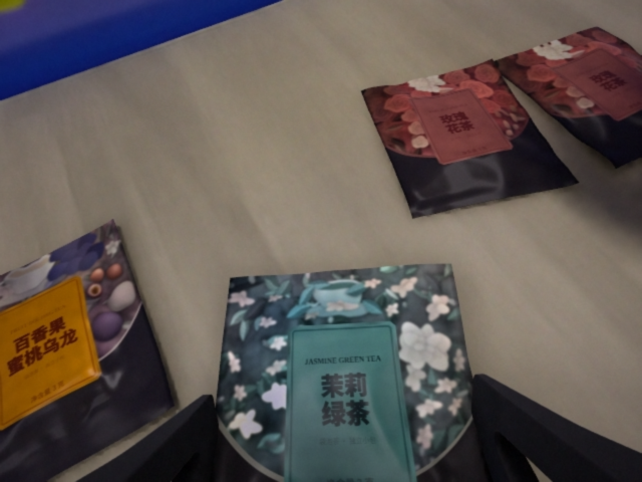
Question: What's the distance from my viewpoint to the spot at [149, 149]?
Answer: 7.8 in

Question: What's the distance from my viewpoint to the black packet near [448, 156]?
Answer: 7.0 in

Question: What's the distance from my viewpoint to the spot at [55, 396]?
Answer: 5.2 in

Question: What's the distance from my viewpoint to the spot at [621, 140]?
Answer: 7.1 in

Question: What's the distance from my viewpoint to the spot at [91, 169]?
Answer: 7.6 in

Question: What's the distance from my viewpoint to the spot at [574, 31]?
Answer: 9.0 in

